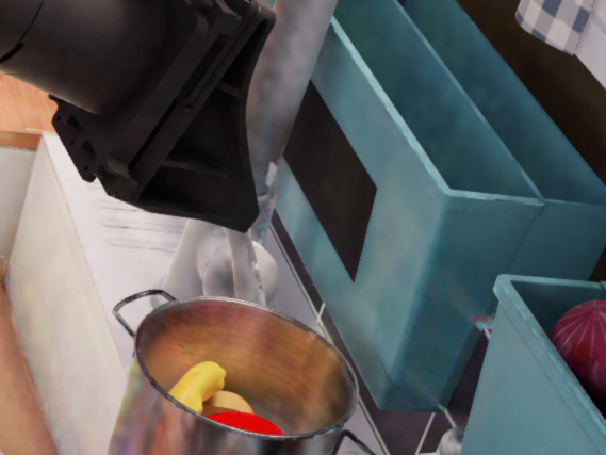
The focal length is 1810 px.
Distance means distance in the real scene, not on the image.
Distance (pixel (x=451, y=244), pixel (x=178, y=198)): 12.6 cm.
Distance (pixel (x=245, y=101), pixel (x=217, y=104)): 1.5 cm.
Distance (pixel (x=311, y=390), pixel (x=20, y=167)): 29.4 cm.
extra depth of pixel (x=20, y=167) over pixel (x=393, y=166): 24.7 cm.
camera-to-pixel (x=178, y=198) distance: 77.5 cm.
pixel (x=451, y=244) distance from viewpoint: 71.9 cm.
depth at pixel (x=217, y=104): 75.4 cm.
